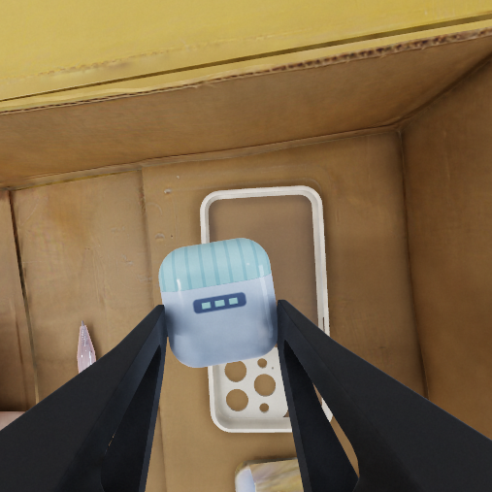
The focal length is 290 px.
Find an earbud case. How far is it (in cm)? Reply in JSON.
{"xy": [229, 321], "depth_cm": 10.5}
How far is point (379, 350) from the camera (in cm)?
18.5
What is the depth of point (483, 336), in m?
0.134
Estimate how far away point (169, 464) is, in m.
0.192
